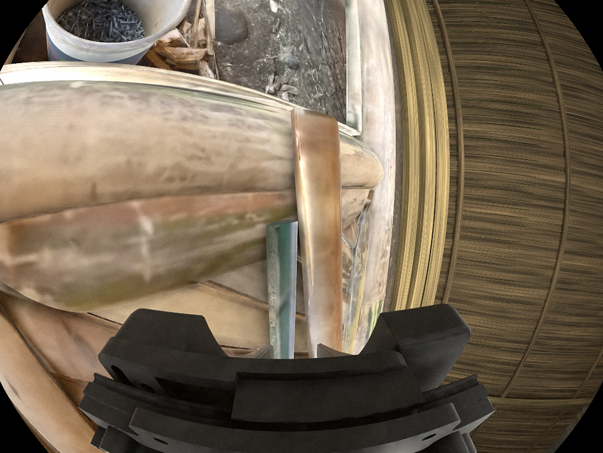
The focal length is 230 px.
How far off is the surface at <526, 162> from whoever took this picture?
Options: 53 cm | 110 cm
110 cm
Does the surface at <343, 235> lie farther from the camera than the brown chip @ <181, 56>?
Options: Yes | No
Yes
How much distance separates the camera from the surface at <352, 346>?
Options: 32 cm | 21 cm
32 cm
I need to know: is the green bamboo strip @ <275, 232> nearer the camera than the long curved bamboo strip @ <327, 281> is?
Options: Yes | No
Yes
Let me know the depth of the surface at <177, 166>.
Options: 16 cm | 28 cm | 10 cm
10 cm
